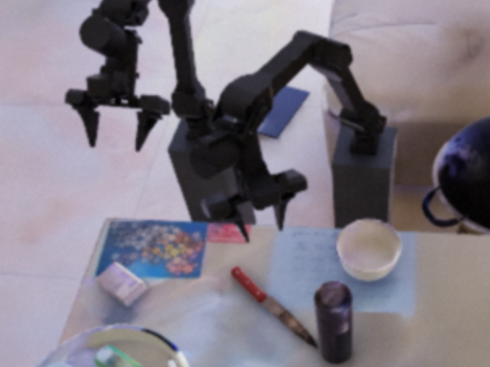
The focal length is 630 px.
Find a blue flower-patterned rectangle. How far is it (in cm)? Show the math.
Location: (141, 241)
Edge pixels: (103, 248), (203, 250)
Span in pixels = √((203 − 103)² + (250 − 248)²) = 100 px
True span ≈ 22.5 cm
Distance = focal length × true span / span in pixels = 630 × 22.5 / 100 = 141.8 cm
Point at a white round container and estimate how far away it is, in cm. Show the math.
Location: (372, 248)
Edge pixels: (339, 259), (401, 238)
Span in pixels = √((401 − 339)² + (259 − 238)²) = 65 px
True span ≈ 12.8 cm
Distance = focal length × true span / span in pixels = 630 × 12.8 / 65 = 124.1 cm
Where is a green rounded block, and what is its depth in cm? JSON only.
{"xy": [120, 366], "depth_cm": 108.1}
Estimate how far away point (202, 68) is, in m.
2.465
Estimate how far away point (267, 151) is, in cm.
216.4
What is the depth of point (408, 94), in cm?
166.9
